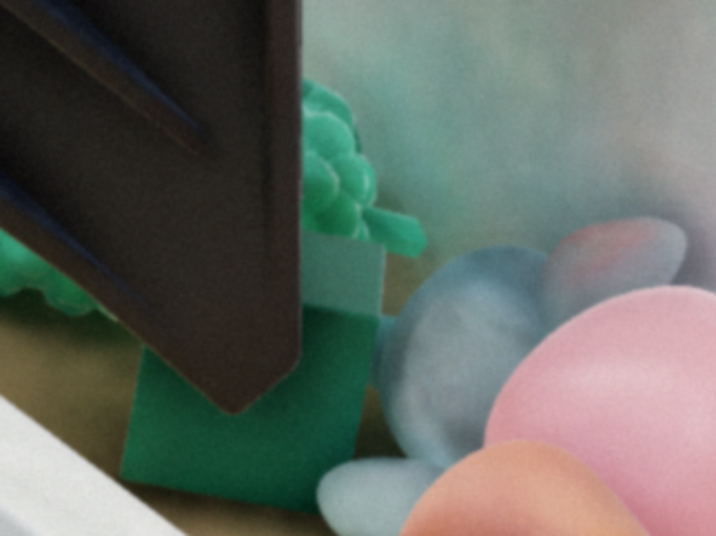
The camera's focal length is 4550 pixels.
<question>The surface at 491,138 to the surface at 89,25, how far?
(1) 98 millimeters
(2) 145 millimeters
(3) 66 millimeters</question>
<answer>1</answer>
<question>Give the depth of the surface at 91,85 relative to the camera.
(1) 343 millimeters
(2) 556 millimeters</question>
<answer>2</answer>
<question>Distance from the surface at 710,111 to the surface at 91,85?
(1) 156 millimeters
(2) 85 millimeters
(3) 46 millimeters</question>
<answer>2</answer>
